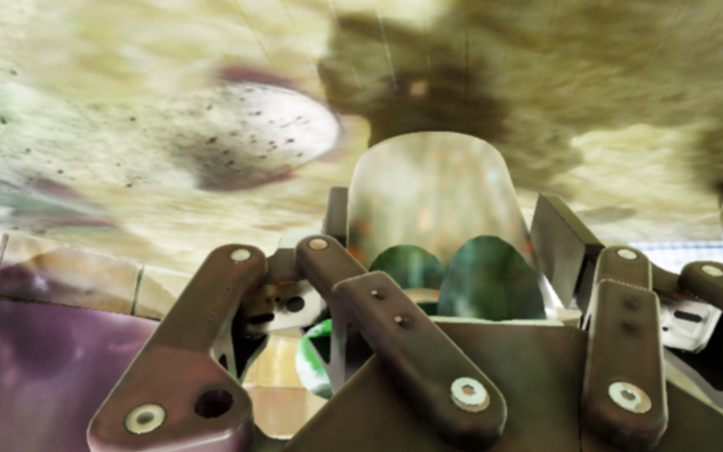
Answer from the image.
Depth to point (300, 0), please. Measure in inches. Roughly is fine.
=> 5 inches
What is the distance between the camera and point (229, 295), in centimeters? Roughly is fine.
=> 10 centimeters
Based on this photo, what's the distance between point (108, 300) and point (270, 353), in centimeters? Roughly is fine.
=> 17 centimeters
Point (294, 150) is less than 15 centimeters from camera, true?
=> No
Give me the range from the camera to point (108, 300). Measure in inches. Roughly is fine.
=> 15 inches
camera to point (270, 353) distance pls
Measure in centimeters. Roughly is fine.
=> 49 centimeters
